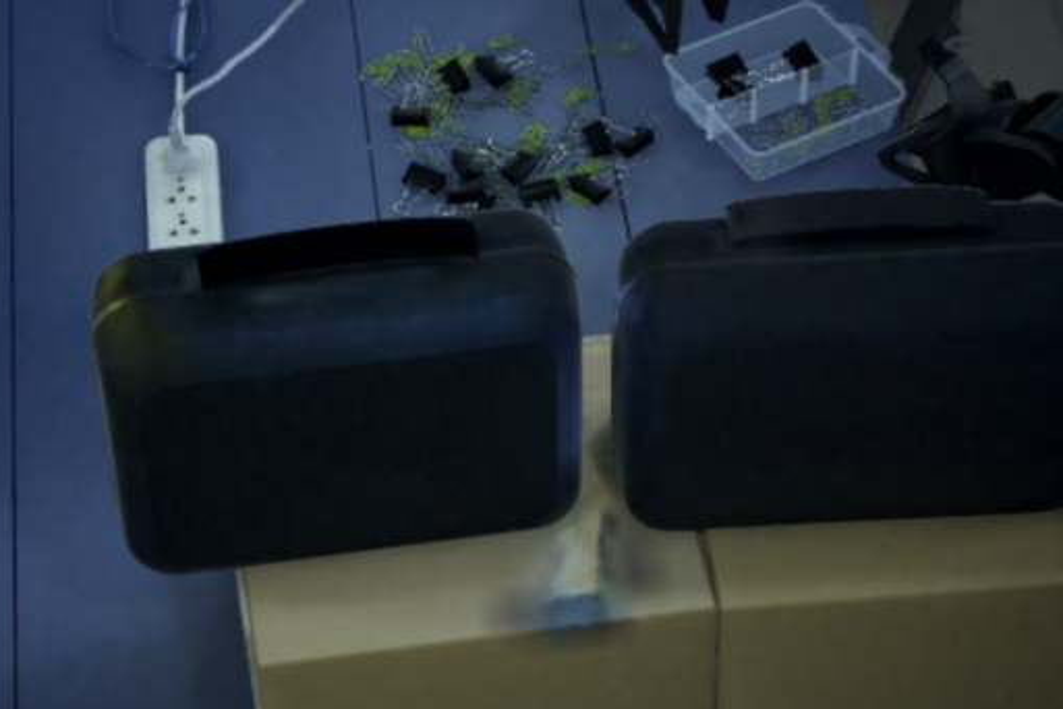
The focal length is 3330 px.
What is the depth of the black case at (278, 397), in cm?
214.2
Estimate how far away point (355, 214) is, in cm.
272.6
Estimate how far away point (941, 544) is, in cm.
223.1
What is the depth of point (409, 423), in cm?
215.6
